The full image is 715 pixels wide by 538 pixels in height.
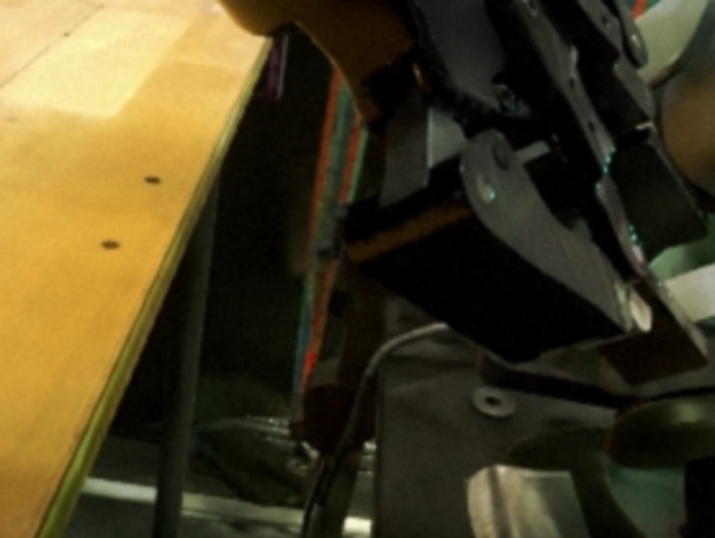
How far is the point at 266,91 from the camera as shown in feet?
2.92

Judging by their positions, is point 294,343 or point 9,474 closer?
point 9,474

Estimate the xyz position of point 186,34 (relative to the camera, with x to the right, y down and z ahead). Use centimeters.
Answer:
(-14.4, -19.6, 74.4)

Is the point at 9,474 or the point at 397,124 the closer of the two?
the point at 397,124

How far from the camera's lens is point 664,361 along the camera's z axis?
214mm

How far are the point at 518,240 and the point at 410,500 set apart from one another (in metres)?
0.19

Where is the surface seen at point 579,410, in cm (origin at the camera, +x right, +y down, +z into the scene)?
(10.0, 6.4, 38.8)

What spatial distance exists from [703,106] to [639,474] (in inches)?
6.27

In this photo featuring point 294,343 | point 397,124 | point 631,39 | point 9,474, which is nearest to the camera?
point 397,124

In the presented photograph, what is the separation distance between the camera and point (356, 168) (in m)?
1.39

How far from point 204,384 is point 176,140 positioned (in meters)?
0.86

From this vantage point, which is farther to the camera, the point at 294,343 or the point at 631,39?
the point at 294,343

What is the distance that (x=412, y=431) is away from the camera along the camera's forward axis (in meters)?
0.35

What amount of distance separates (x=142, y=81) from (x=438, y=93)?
505 millimetres

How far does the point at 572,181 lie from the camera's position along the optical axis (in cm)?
18.1

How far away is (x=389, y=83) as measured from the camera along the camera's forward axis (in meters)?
0.17

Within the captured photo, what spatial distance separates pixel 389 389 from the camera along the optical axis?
0.37 metres

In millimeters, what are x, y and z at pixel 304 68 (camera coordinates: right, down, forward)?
(-68, -256, 1134)

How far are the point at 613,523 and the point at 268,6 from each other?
9.30 inches

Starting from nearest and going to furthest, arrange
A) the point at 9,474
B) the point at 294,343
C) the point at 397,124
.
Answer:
the point at 397,124 → the point at 9,474 → the point at 294,343

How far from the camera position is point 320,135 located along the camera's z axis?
1215 mm

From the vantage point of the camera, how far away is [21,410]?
0.29 m

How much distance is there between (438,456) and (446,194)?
0.22 metres
